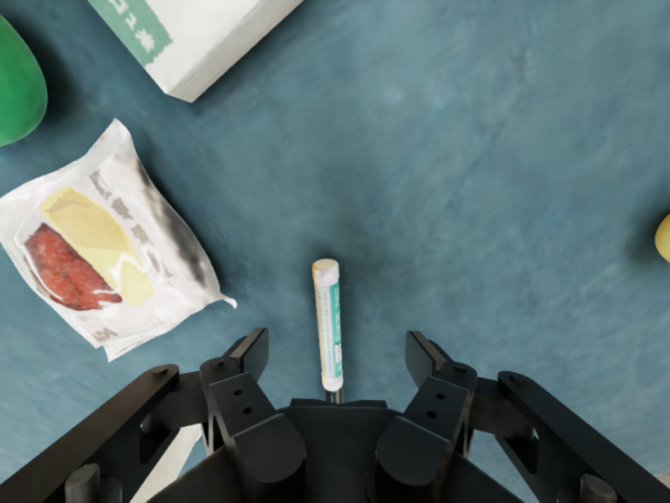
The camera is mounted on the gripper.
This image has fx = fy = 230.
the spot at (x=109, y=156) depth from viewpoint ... 4.1 inches
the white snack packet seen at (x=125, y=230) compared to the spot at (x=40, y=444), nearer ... the white snack packet seen at (x=125, y=230)
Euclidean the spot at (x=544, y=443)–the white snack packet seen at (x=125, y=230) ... 7.0 inches
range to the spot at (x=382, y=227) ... 5.5 inches
